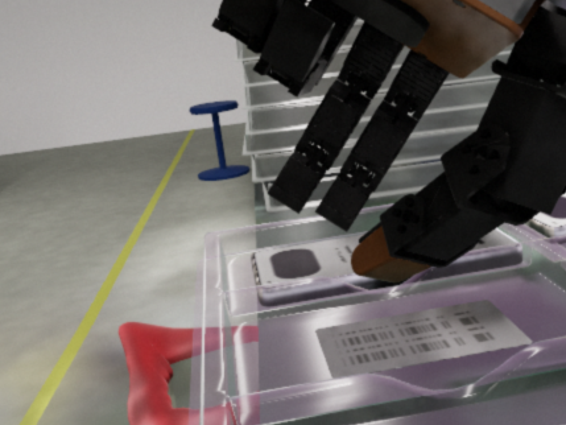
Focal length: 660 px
What is the distance between the camera and the white label seen at [428, 345]? Measure in inches. 10.6
The surface at [133, 387] vs the surface at [363, 56]: is the first one farther from the camera? (Y/N) Y
Work out how far the surface at [305, 29] is from the camera's viewpoint. Measure in inches. 11.2
How far into the scene is the surface at [57, 358], counting from the camera? Measure in inches. 79.6
I want the one farther from the camera, the surface at [430, 346] or the surface at [157, 407]. surface at [157, 407]
How far is the white label seen at [428, 345] located from the surface at [133, 387]? Measure in inches. 37.4
Along the viewing direction, how far away is the surface at [239, 17]? Measure in inches. 11.9
